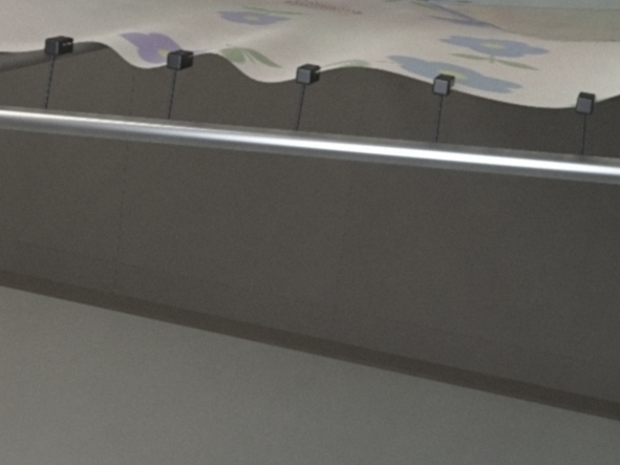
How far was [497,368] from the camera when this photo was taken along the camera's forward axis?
9.437 feet

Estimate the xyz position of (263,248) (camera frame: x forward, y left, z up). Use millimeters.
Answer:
(2975, 117, -39)

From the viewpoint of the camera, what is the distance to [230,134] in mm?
959

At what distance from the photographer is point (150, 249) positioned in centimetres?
306.9

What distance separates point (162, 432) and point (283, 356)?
0.503 m

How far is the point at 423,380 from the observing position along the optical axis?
9.325 ft

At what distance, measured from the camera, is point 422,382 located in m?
2.830

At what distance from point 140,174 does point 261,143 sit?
83.01 inches

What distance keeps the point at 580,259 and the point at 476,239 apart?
0.846 ft

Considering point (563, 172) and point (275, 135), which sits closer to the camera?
point (563, 172)

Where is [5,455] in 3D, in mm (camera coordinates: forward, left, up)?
(2323, 580, -423)

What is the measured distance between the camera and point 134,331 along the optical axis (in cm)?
294.5

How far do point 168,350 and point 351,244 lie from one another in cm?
51.4

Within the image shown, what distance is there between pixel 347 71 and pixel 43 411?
1.037m

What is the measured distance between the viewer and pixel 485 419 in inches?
105.28

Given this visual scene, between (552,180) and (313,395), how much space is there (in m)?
0.758

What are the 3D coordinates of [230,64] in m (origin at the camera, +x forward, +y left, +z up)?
(2.871, 0.199, 0.420)

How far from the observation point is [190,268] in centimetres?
305.0

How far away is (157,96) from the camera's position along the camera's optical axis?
2950 millimetres
